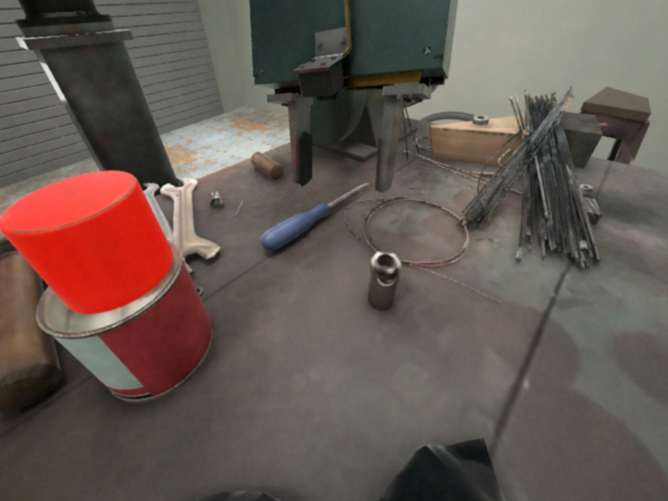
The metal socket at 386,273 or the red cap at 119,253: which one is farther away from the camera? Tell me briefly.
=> The metal socket lies farther out.
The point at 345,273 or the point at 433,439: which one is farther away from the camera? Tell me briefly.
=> The point at 345,273 lies farther out.
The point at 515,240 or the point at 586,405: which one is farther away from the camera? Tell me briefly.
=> The point at 515,240 lies farther out.
